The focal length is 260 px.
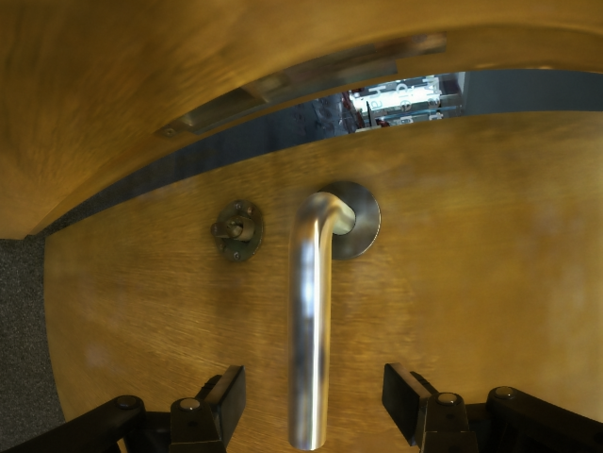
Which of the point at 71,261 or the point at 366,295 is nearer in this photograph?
the point at 366,295

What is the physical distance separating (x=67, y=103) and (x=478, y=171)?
0.21 meters

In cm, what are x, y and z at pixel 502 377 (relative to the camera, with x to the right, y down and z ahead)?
(11.8, 8.9, 10.2)

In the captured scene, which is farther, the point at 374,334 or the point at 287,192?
the point at 287,192

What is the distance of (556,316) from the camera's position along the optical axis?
0.307ft

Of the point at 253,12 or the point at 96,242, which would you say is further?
the point at 96,242

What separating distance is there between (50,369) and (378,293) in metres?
1.08

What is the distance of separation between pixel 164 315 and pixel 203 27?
24.6 cm

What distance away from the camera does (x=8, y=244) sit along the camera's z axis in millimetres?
449

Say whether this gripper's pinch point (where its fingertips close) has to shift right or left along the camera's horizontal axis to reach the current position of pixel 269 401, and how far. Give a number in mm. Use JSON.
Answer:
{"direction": "left", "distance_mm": 30}

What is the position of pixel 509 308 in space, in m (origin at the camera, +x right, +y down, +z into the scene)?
(0.117, 0.046, 0.110)

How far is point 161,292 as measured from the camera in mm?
229

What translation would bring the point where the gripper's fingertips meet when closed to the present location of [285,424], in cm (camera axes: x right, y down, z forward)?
(-1.8, 7.5, 5.0)

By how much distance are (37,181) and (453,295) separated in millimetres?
318

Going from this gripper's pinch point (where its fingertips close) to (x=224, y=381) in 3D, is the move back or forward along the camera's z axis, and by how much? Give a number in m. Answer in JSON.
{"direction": "back", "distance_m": 0.023}

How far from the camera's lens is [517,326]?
0.344 ft

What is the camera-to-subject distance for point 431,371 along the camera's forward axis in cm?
12.3

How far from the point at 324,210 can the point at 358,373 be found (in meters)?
0.10

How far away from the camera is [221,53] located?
0.07 meters

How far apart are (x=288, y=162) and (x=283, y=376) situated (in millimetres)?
153

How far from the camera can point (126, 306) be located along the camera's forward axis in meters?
0.26

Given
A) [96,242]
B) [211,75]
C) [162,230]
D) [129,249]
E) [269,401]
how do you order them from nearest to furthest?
[211,75], [269,401], [162,230], [129,249], [96,242]

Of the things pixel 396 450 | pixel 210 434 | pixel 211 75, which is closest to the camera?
pixel 210 434

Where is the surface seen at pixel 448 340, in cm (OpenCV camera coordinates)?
(8.4, 6.5, 12.2)

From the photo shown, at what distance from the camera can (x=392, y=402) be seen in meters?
0.09

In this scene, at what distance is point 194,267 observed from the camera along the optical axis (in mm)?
211

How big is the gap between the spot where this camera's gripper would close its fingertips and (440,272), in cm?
9.0
